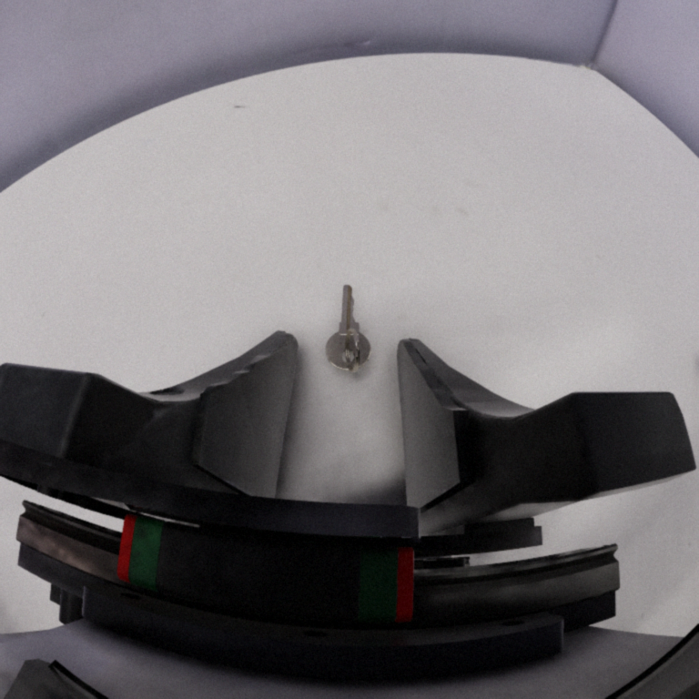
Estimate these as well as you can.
> Could you tell me how far apart the spot at (434, 84) and the small silver key at (360, 350) really are? Answer in inches. Digits only.
11.5
> Between the spot at (249, 608) and the small silver key at (360, 350), which is further from where the shot was taken?
small silver key at (360, 350)
> Is the spot at (431, 45) in excess of 30 in from the lens? Yes or no?
No.
> Compute the depth of the spot at (581, 675) in camera coordinates. Answer in inches. Digits only.
0.6
> For this image, is the camera closer to the spot at (434, 84) or not, when compared with the spot at (547, 167)? Yes or no?
No.
> Depth estimate for the spot at (220, 278), please. Answer in inches. Digits only.
6.9
> Estimate how far from the lens the spot at (110, 361) is. Answer in inches. Digits only.
6.1
> Measure how far the spot at (431, 45) and the spot at (220, 278) are from each other. Answer in inches. Digits only.
17.4
